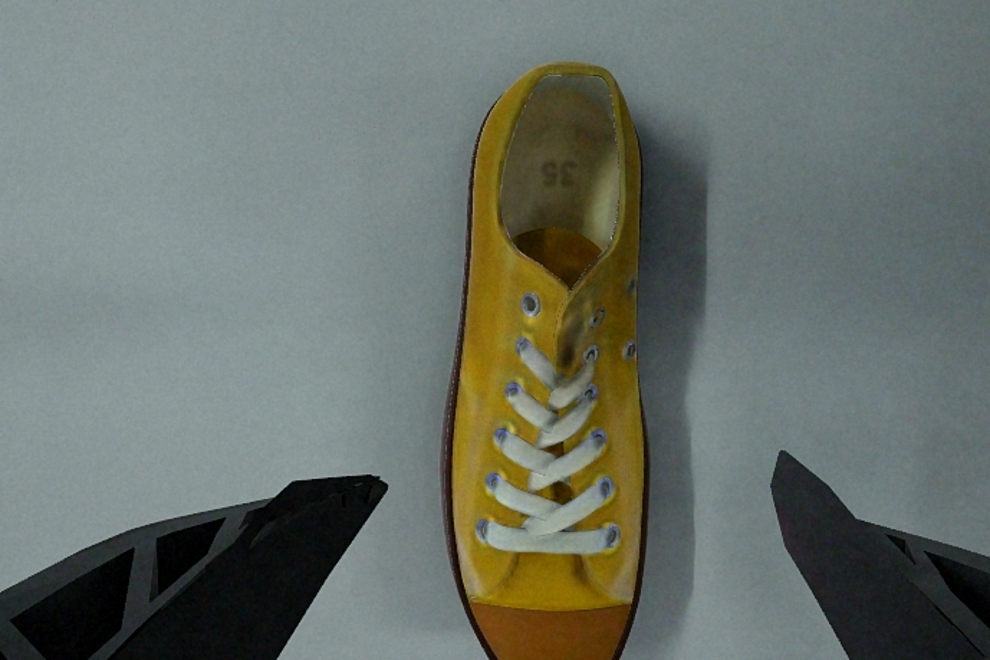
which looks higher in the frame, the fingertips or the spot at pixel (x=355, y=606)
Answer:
The fingertips.
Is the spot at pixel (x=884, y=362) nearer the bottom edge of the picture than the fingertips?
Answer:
No.
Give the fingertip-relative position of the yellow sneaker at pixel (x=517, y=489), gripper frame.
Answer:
Left: 0.020 metres; down: 0.045 metres; forward: 0.087 metres.
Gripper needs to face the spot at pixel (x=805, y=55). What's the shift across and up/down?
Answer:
Right: 0.094 metres; up: 0.113 metres.
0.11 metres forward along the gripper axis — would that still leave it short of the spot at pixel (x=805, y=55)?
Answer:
Yes.
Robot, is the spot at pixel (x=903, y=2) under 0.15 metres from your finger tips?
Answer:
No.
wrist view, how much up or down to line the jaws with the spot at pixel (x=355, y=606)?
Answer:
Down: 0.122 metres.
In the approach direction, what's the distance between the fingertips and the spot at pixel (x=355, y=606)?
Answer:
Roughly 0.133 metres.
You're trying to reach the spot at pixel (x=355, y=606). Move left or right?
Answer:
Left.
